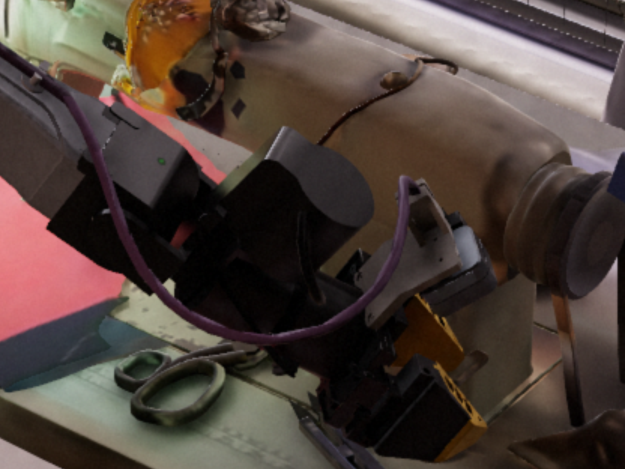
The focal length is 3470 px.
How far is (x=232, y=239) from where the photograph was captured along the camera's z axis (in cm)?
198.5

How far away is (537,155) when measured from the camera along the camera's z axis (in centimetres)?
221.0

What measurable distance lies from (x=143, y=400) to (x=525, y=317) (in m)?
0.260

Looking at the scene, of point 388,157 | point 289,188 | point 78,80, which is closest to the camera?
point 289,188

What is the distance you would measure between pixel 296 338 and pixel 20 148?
0.661 feet

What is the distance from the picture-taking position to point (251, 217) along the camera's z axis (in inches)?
77.62

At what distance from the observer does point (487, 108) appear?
7.333 ft

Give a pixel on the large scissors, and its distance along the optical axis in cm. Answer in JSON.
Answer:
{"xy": [224, 349], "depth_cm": 235.5}

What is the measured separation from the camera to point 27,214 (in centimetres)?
249.4

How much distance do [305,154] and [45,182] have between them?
149mm

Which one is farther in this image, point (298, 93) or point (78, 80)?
point (78, 80)

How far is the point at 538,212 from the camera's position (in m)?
2.189

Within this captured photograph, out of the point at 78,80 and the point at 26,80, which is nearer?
the point at 26,80

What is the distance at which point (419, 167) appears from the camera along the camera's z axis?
2222 millimetres

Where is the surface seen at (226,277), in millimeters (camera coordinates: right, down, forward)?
(-50, 25, 1989)

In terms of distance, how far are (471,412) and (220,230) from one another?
0.637 feet

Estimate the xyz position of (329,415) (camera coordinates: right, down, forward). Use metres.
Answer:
(0.010, 0.106, 2.038)

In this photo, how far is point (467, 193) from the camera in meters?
2.207
